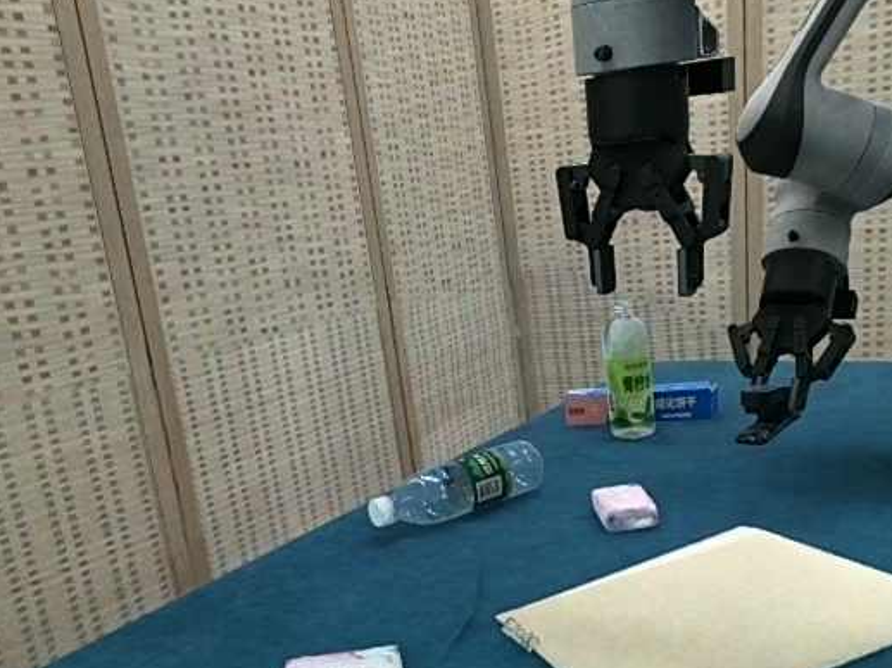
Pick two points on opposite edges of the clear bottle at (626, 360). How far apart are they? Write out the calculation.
Real size ≈ 19.0 cm
Opposite edges: (620, 300), (634, 438)
Apparent size = √((634 - 620)² + (438 - 300)²) = 139 px
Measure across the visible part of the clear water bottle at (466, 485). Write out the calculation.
Real size ≈ 6.2 cm
Opposite edges: (458, 459), (475, 510)
Apparent size = √((475 - 458)² + (510 - 459)²) = 54 px
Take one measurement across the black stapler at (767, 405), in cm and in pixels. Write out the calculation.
Real size ≈ 5.9 cm
Opposite edges: (767, 385), (767, 443)
Apparent size = 443 - 385 = 58 px
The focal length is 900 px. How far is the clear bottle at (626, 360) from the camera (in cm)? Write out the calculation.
Depth = focal length · real size / apparent size = 900 · 19.0 / 139 = 123.0 cm
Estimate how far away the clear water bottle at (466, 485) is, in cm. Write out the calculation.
Depth = focal length · real size / apparent size = 900 · 6.2 / 54 = 103.3 cm
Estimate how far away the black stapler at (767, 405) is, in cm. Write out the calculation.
Depth = focal length · real size / apparent size = 900 · 5.9 / 58 = 91.6 cm
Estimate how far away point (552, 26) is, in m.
1.78
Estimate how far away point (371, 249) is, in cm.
151.3
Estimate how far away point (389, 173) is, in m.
1.56
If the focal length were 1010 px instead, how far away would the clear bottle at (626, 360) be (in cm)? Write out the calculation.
Depth = focal length · real size / apparent size = 1010 · 19.0 / 139 = 138.1 cm
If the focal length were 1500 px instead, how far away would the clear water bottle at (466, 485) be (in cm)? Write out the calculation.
Depth = focal length · real size / apparent size = 1500 · 6.2 / 54 = 172.2 cm
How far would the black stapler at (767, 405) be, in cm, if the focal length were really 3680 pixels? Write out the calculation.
Depth = focal length · real size / apparent size = 3680 · 5.9 / 58 = 374.3 cm
